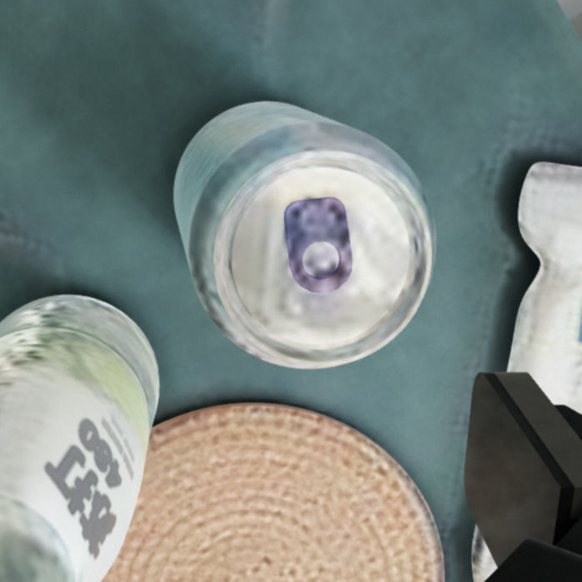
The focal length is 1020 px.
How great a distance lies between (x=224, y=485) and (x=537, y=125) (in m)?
0.18

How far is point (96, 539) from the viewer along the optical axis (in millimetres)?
248

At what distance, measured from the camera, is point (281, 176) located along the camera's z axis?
254 millimetres

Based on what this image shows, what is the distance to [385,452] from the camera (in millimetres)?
393

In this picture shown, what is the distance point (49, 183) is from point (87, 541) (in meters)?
0.16

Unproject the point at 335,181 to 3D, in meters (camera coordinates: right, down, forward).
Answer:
(0.011, -0.027, 0.255)

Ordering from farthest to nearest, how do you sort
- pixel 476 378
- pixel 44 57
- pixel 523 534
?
pixel 44 57
pixel 476 378
pixel 523 534

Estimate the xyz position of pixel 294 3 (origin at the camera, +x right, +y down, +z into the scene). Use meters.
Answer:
(0.001, -0.100, 0.359)

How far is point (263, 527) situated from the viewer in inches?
15.52

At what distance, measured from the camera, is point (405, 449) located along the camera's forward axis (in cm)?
40.1

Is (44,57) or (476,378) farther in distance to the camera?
(44,57)

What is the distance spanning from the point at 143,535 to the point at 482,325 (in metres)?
0.15

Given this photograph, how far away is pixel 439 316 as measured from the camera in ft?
1.28

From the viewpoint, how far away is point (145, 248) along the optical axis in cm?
37.2

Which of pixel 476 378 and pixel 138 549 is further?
pixel 138 549

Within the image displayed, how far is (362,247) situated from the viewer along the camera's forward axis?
0.26 meters
